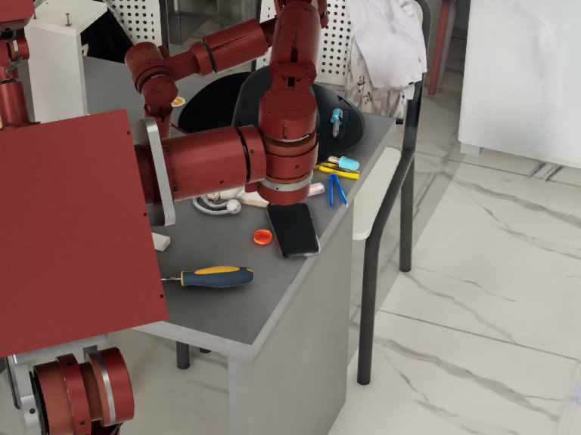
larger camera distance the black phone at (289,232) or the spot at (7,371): black phone at (289,232)
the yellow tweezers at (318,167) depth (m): 2.7
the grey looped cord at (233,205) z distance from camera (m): 2.6
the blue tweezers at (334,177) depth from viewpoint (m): 2.7
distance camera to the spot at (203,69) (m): 2.2
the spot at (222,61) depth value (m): 2.2
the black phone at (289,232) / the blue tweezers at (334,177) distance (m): 0.2
